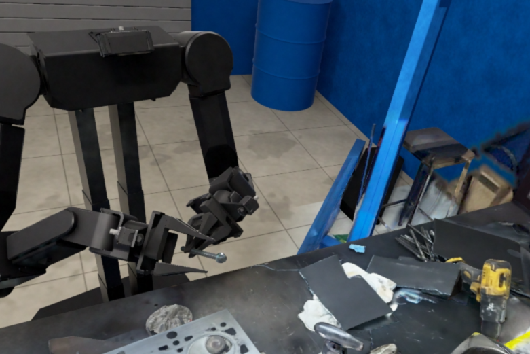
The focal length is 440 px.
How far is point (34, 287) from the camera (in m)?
2.03
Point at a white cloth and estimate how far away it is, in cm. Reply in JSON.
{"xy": [376, 281], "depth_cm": 110.4}
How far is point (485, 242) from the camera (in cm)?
134.5
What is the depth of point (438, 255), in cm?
127.4
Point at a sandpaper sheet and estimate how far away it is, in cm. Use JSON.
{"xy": [417, 269], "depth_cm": 115.7}
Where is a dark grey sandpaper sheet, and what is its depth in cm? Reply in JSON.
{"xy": [366, 305], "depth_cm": 104.3}
